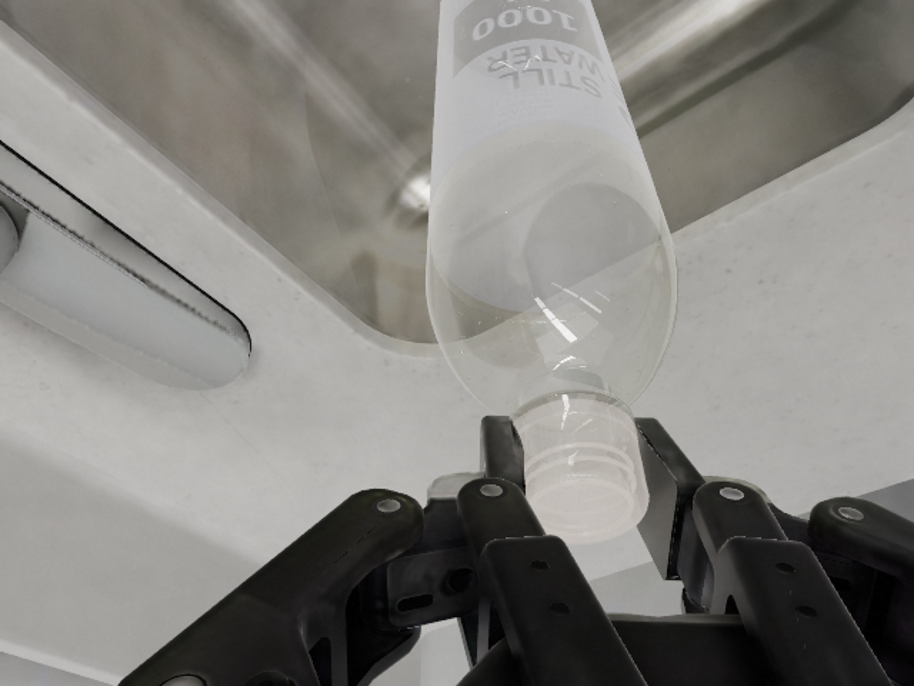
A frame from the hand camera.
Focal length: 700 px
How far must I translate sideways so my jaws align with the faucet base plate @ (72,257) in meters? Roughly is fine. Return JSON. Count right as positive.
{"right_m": -0.18}

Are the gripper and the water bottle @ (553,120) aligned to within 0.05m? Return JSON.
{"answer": false}

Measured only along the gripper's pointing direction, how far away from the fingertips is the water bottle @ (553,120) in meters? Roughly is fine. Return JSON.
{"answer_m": 0.05}

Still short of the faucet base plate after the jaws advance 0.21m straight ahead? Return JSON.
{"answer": false}

